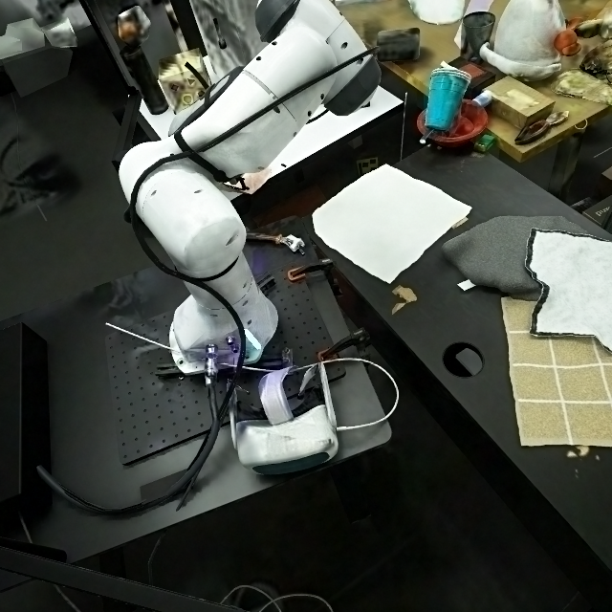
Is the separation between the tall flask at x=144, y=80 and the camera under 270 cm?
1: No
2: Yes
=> 2
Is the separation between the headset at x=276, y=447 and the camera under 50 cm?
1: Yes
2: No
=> 2
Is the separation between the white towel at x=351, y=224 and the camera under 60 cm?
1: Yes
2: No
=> 2
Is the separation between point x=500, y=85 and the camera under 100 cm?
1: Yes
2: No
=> 2
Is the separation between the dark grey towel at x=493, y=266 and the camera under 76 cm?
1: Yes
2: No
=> 2
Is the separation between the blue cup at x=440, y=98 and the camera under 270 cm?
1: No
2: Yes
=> 2
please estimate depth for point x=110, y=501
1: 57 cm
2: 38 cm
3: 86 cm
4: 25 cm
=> 3
